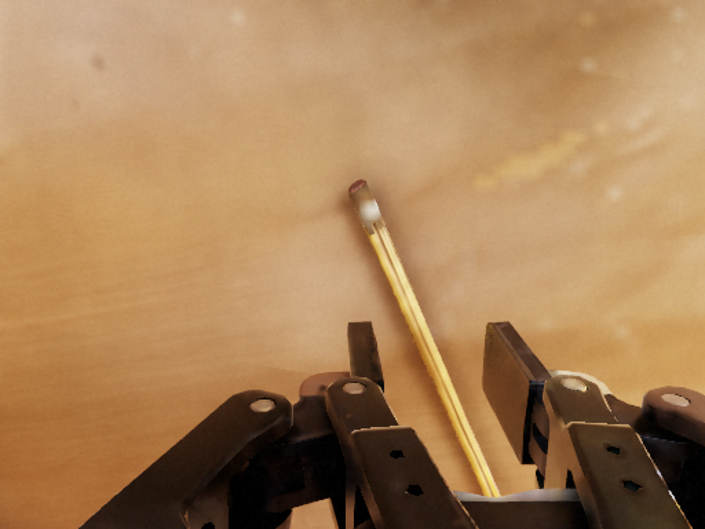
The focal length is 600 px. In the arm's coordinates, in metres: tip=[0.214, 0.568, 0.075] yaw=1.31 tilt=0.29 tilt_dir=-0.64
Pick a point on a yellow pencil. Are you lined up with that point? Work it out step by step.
Yellow pencil: at (466, 433)
Going straight down, the gripper lands at: (424, 283)
Error right in the image ≈ 0.021 m
Error up in the image ≈ -0.064 m
Image right, in the arm's axes = (cos(yaw), sin(yaw)) = (cos(1.31), sin(1.31)) = (0.258, 0.966)
Image up, in the arm's axes = (-sin(yaw), cos(yaw)) = (-0.966, 0.258)
Move = error right × image right + error up × image up = 0.021 × (0.258, 0.966) + (-0.064) × (-0.966, 0.258) = (0.067, 0.004) m
New position = tip + move = (0.214, 0.568) + (0.067, 0.004) = (0.281, 0.572) m
Distance to move = √(0.067² + 0.004²) = 0.067 m
Lined up (within 0.02 m)? 0.067 ≥ 0.02, so no
